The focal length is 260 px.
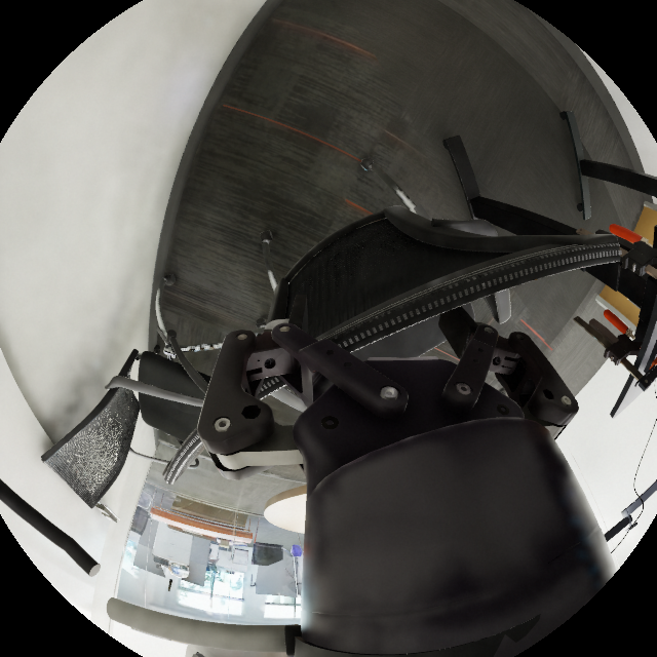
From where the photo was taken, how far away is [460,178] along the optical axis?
801 millimetres

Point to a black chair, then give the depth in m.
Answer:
(166, 401), 0.825 m

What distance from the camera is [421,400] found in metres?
0.08

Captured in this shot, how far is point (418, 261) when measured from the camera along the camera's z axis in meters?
0.35

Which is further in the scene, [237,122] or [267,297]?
[267,297]

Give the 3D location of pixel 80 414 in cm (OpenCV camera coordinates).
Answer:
(-83.6, 28.9, 55.7)

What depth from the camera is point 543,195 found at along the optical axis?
85.6 centimetres

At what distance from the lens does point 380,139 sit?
2.557 ft

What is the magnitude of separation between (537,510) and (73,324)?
84.3 centimetres

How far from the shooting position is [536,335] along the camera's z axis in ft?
4.43

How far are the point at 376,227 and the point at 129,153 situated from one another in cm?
65.6

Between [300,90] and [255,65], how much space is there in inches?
8.57

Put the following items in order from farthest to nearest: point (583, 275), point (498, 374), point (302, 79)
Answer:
1. point (583, 275)
2. point (302, 79)
3. point (498, 374)

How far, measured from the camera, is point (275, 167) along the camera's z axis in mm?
832

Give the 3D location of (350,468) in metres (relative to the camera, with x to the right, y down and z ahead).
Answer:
(0.004, 0.027, 0.046)

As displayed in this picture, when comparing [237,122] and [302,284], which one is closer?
[302,284]

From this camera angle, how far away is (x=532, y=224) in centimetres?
54.1

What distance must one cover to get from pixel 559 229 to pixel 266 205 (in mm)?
983
